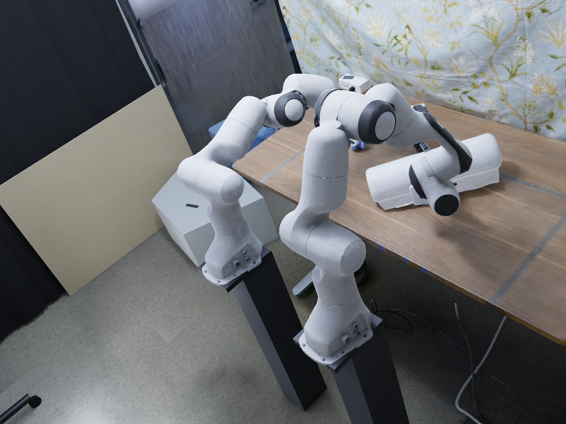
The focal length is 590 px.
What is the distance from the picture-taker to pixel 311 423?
2482 mm

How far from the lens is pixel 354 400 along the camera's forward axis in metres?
1.89

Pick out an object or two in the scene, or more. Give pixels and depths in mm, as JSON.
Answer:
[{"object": "white power strip box", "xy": [346, 84], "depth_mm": 2665}]

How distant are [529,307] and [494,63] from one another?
0.92 metres

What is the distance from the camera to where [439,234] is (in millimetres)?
1876

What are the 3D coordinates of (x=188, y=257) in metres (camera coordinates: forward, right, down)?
(3.483, -0.557, 0.269)

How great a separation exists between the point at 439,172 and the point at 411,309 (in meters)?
1.28

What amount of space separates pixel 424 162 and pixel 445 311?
126.1cm

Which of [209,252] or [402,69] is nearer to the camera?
[209,252]

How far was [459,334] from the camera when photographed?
2.60 metres

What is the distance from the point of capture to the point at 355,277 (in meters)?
2.94

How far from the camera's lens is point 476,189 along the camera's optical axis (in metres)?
1.98

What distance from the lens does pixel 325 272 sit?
146.3 centimetres

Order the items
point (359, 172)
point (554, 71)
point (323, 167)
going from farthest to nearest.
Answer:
point (359, 172), point (554, 71), point (323, 167)

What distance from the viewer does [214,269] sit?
1.95 m

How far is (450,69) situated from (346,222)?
719mm

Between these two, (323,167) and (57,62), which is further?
(57,62)

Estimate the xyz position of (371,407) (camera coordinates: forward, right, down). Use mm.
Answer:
(1839, 275, 608)
